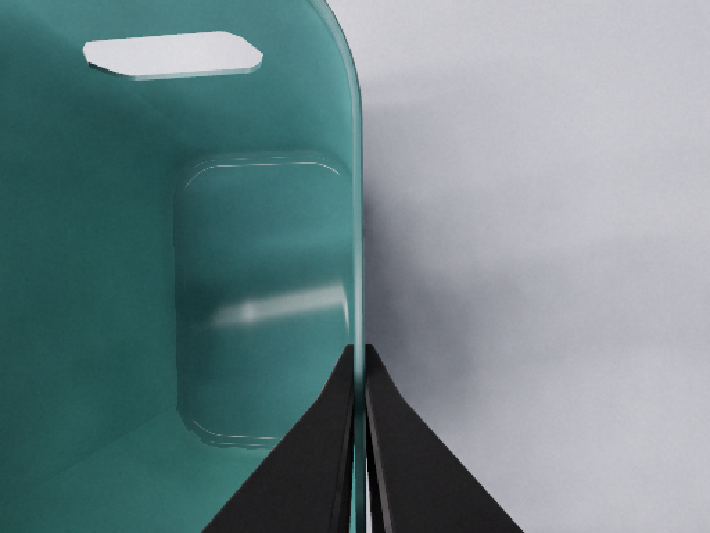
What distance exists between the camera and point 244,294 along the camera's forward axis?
0.774ft

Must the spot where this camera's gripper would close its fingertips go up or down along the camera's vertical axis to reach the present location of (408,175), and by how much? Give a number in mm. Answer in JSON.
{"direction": "up", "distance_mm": 100}

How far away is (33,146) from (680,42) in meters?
0.39

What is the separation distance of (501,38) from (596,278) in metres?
0.18

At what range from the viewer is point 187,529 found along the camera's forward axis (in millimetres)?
172

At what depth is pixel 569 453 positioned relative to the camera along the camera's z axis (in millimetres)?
224

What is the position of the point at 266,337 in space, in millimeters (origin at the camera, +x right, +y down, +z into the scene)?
(-67, 54, 235)

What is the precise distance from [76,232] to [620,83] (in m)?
0.36

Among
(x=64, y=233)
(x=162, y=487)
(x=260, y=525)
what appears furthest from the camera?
(x=162, y=487)

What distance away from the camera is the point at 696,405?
215 millimetres

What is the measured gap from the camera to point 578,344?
0.22m

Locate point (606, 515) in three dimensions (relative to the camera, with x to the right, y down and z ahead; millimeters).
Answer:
(181, 179, 222)

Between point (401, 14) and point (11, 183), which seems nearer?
point (11, 183)

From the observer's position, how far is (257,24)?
0.11m

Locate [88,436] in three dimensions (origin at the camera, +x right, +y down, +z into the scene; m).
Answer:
(-0.150, 0.096, 0.174)

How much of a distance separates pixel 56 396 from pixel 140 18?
180 mm

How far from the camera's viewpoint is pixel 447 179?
0.23 m

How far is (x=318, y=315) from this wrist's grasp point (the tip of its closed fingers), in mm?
124

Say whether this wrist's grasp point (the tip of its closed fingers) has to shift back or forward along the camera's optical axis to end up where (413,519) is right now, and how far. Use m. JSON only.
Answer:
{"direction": "back", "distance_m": 0.068}

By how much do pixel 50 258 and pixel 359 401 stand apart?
17.6 centimetres

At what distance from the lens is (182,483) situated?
0.20m

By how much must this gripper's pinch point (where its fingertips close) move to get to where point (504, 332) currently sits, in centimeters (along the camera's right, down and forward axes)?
(10.7, 1.6, 11.5)

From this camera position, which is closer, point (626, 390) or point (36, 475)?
point (36, 475)

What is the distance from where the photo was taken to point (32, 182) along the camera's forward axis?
0.15 m

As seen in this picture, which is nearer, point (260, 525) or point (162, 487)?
point (260, 525)

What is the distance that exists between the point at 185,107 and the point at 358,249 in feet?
0.51

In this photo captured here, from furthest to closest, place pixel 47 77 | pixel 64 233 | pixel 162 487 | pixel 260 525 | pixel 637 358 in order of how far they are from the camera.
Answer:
pixel 637 358 > pixel 162 487 > pixel 64 233 > pixel 47 77 > pixel 260 525
